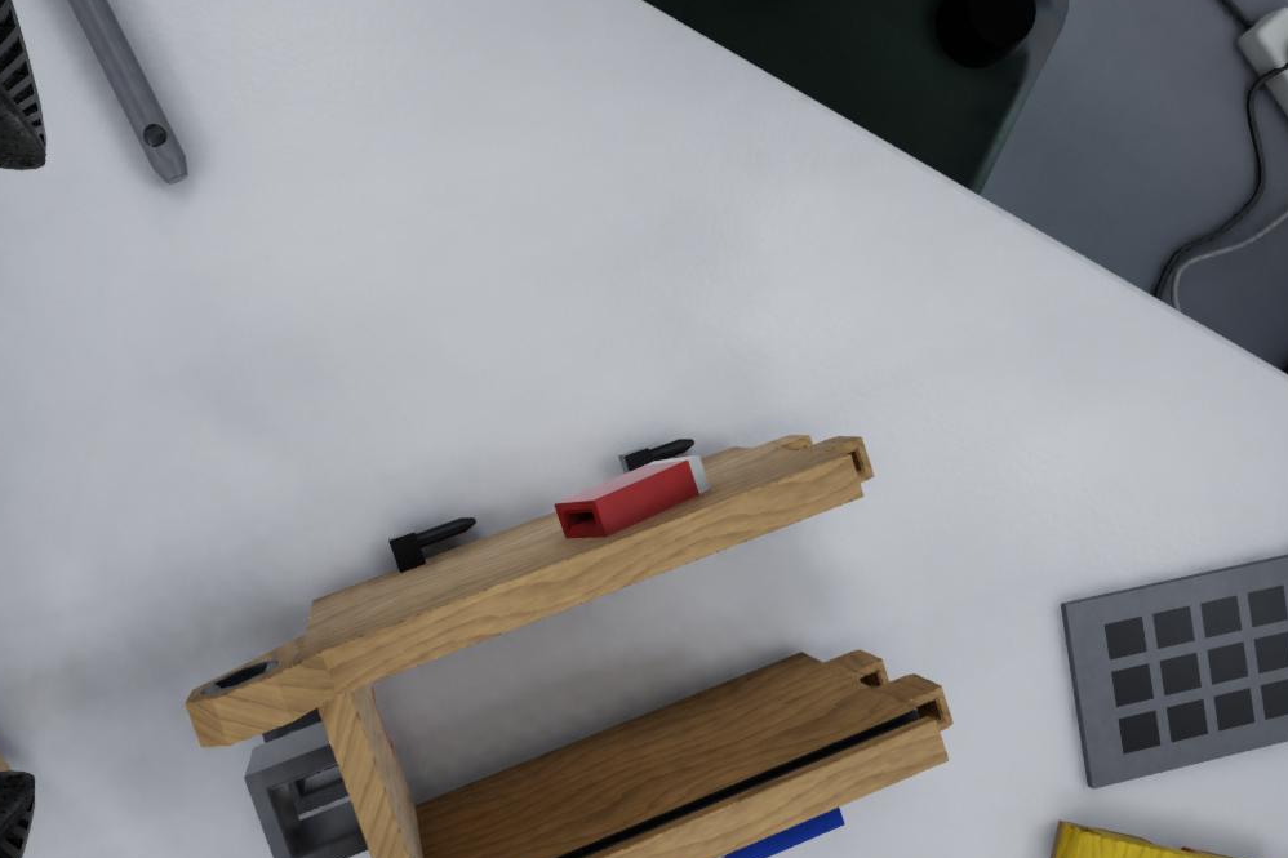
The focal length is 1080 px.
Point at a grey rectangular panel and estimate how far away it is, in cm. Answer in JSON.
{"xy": [1238, 667], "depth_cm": 36.5}
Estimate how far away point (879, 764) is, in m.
0.263
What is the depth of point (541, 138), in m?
0.329
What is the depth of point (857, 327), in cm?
34.5
